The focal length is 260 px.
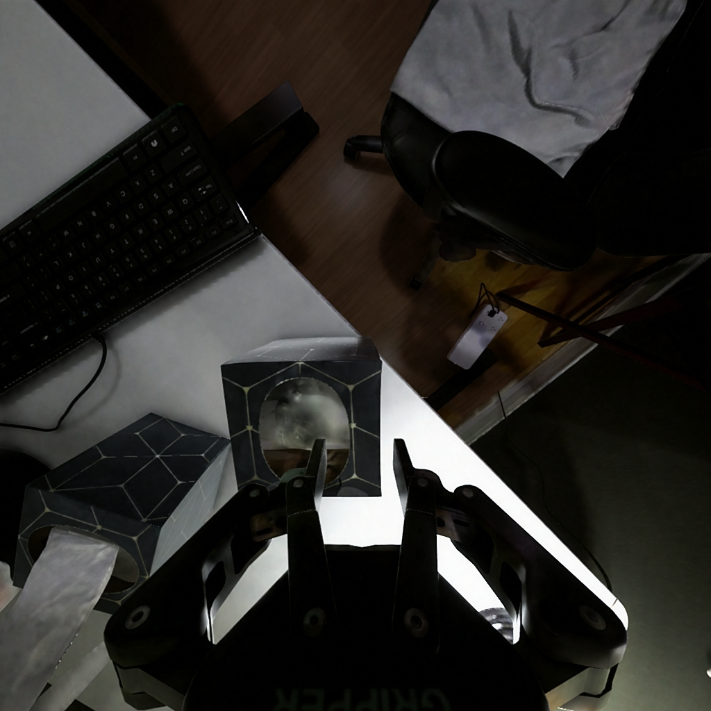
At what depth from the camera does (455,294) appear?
1.015 meters

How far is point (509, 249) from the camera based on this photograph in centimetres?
49.1

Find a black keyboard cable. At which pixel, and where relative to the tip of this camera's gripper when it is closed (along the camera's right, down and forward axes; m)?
[103,342], offset (-0.292, -0.076, 0.130)

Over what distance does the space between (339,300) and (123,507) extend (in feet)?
2.920

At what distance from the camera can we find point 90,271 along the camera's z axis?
0.272m

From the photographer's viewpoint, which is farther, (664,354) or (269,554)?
(664,354)

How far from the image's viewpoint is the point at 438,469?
1.130 ft

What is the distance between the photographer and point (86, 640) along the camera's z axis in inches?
16.57

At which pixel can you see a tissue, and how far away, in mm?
(30, 647), 180 mm

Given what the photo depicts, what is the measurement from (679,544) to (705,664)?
0.541ft

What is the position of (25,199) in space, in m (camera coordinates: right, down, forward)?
(-0.354, -0.167, 0.278)

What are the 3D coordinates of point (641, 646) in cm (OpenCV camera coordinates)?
(46.8, 47.6, 42.5)

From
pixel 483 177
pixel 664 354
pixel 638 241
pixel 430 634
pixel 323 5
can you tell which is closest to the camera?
pixel 430 634

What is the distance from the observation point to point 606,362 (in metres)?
0.863

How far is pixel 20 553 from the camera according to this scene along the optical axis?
0.719 ft

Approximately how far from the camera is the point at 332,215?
95.8 cm

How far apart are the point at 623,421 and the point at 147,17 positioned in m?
1.883

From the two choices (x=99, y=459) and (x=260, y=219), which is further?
(x=260, y=219)

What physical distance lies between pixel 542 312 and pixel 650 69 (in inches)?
20.86
